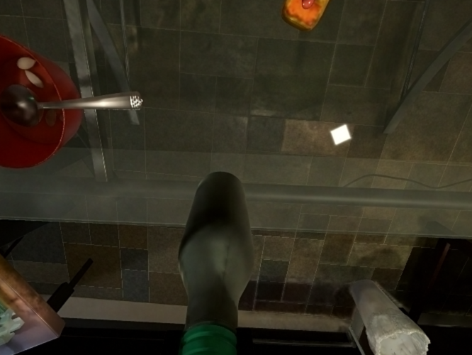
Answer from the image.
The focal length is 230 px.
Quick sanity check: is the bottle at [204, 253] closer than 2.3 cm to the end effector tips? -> No.
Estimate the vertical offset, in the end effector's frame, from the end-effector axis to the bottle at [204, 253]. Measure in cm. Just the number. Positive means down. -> -2.3
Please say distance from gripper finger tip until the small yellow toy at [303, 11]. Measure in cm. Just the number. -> 24.6
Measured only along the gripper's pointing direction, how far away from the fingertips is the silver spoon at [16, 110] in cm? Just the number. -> 18.2
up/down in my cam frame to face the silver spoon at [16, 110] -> up
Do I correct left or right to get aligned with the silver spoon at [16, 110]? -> left
